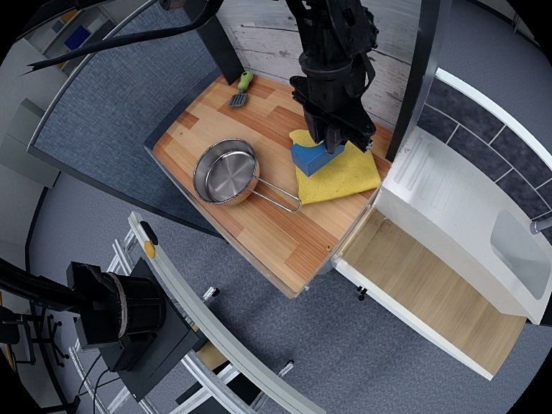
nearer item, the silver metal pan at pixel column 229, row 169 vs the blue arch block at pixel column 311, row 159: The blue arch block.
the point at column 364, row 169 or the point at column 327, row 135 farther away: The point at column 364, row 169.
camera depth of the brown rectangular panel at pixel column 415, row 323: 268 mm.
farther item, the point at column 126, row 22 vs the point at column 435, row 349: The point at column 435, row 349.
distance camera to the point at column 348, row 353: 659 mm.
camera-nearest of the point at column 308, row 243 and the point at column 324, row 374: The point at column 308, row 243.
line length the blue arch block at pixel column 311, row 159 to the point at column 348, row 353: 795 mm.
